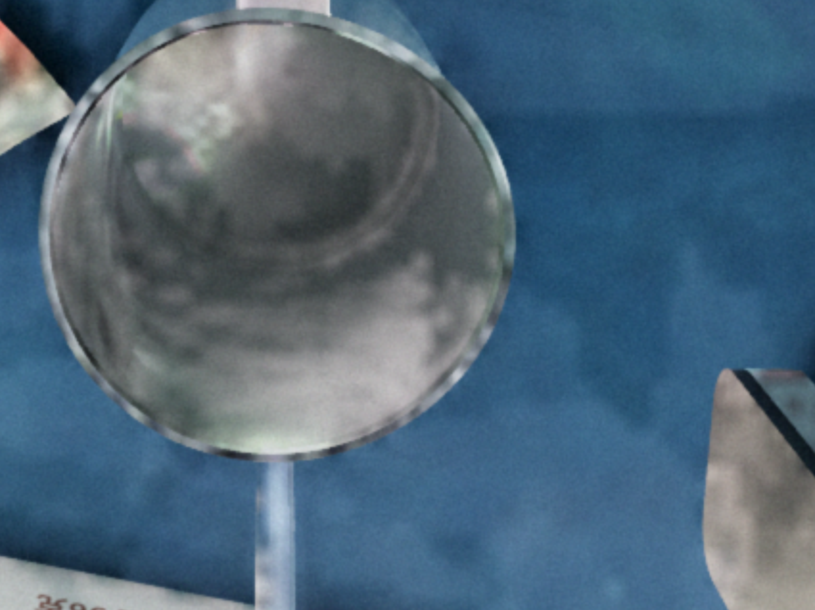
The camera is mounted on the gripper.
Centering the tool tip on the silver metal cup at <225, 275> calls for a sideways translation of 1 cm to the left.
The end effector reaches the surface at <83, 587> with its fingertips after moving 4 cm to the left, 10 cm down and 13 cm forward.
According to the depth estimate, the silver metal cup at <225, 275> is 28 cm from the camera.
